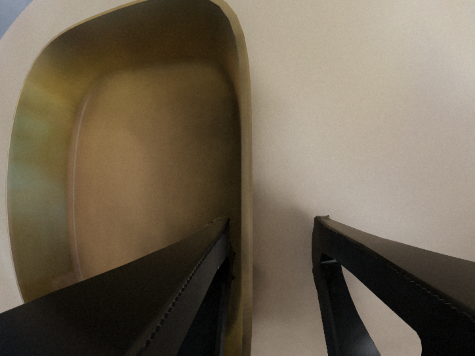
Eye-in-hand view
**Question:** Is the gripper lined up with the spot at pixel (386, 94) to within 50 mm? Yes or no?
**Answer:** No

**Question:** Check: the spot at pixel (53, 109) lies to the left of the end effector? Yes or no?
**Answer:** Yes

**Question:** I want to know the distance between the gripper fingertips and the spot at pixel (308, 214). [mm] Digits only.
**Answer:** 30

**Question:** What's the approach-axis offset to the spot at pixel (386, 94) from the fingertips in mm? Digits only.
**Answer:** 43

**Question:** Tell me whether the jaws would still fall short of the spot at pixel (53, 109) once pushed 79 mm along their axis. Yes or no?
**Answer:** No

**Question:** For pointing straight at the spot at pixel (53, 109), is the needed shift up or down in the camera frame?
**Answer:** up

